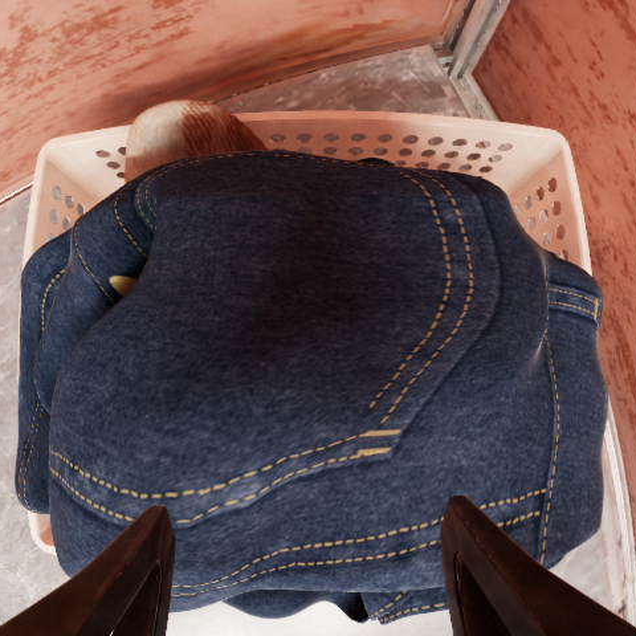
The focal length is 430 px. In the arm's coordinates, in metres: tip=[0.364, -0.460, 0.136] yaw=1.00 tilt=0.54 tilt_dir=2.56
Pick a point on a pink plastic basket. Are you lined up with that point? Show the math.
Pink plastic basket: at (553, 153)
Going straight down, the gripper lands at: (305, 489)
Gap right in the picture: about 0.168 m
Gap up in the picture: about 0.168 m
Picture right, in the arm's axes = (cos(yaw), sin(yaw)) = (cos(1.00), sin(1.00)) = (0.540, 0.841)
Picture up, in the arm's axes = (-sin(yaw), cos(yaw)) = (-0.841, 0.540)
Move = gap right * picture right + gap up * picture up = 0.168 * (0.540, 0.841) + 0.168 * (-0.841, 0.540) = (-0.051, 0.232) m
Target = tip + move = (0.364, -0.460) + (-0.051, 0.232) = (0.313, -0.228) m
Distance to move = sqrt((-0.051)^2 + 0.232^2) = 0.238 m
Lined up (within 0.02 m)? 0.238 >= 0.02, so no
